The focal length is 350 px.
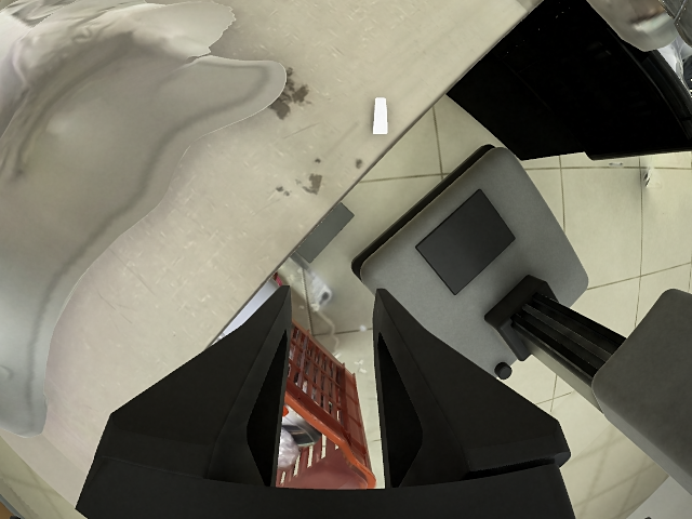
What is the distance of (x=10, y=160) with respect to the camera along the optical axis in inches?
4.73

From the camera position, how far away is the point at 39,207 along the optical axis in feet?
0.447

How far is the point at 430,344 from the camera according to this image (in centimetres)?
7.4

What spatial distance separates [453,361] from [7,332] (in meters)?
0.266

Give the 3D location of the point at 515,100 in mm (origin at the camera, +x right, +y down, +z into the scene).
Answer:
(372, -351, 661)

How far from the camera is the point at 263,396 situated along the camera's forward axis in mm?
95

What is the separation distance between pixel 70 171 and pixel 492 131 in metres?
0.973

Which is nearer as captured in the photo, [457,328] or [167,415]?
[167,415]

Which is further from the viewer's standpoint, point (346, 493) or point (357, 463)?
point (357, 463)

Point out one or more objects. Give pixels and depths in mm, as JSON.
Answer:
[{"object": "red plastic basket", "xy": [344, 465], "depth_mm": 520}]

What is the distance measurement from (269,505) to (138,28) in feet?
0.661

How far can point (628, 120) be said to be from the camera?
41.9 cm

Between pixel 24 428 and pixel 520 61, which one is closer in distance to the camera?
pixel 24 428

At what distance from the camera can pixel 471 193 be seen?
73.5 centimetres

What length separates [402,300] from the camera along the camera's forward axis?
2.522ft

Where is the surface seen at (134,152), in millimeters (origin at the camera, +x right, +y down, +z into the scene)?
(-107, -54, 151)

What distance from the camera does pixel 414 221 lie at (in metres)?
0.767

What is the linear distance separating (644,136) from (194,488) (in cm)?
68.2
